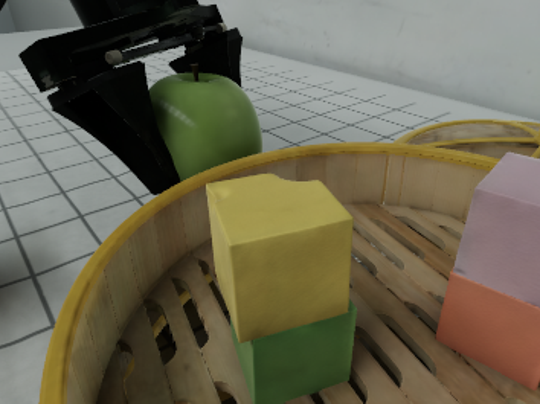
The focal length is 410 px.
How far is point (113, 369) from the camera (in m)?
0.149
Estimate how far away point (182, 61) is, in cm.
29.0
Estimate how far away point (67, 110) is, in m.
0.212
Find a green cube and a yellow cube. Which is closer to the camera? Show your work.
Green cube: at (330, 346), depth ≈ 13.2 cm
Yellow cube: at (304, 232), depth ≈ 10.7 cm
Comparison: 10.7 < 13.2
Closer: yellow cube
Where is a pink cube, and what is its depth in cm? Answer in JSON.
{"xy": [508, 224], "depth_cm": 12.4}
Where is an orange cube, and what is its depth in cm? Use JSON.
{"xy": [505, 349], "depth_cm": 13.9}
